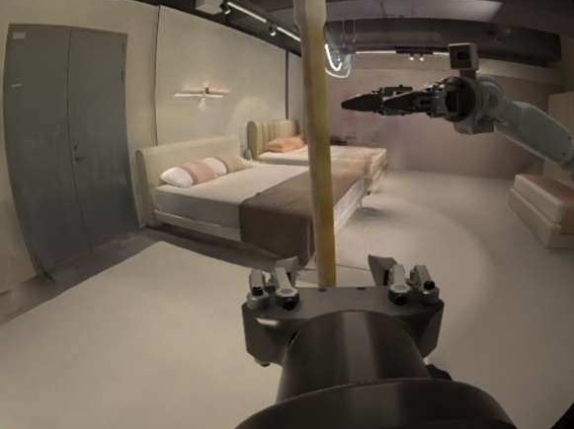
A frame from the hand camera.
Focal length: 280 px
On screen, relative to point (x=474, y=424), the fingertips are higher.
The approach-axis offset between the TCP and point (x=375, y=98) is 3.5 in.
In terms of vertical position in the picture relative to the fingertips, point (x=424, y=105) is further up.
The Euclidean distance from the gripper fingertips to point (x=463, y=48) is 14.0 in.
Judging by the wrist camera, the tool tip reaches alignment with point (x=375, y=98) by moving up.
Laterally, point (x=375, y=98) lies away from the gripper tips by 2.2 in to the right.
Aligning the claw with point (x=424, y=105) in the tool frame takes 3.7 in to the right and 5.6 in up.
